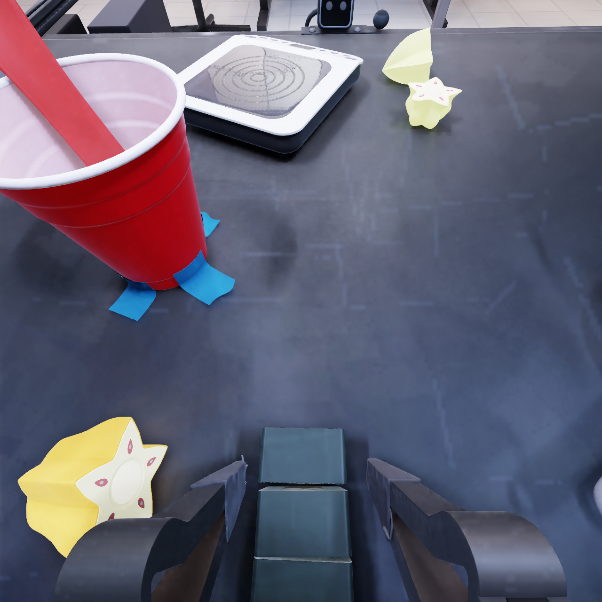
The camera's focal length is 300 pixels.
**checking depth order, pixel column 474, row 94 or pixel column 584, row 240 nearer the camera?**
pixel column 584, row 240

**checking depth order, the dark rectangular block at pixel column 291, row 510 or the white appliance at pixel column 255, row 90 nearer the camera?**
the dark rectangular block

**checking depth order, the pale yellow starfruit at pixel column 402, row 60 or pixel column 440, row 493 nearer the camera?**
pixel column 440, row 493

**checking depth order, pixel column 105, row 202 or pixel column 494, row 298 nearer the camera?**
pixel column 105, row 202

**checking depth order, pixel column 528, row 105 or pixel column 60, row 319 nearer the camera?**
pixel column 60, row 319

